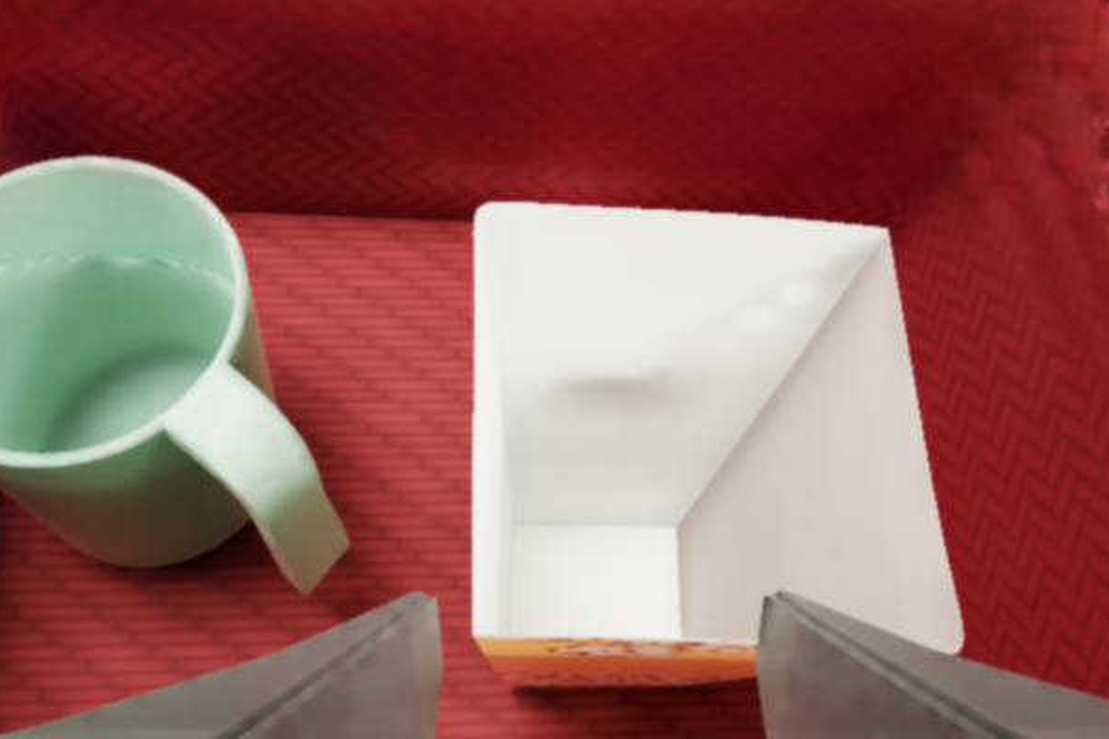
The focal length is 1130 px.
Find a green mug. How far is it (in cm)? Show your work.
Location: (119, 271)
Endpoints: (13, 171), (159, 565)
Apparent span = √((159 - 13)² + (565 - 171)²) = 420 px
True span ≈ 12.5 cm
Depth = focal length · true span / apparent span = 1130 · 12.5 / 420 = 33.6 cm
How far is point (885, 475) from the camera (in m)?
0.244
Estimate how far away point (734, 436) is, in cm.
33.6
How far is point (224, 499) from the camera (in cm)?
33.7
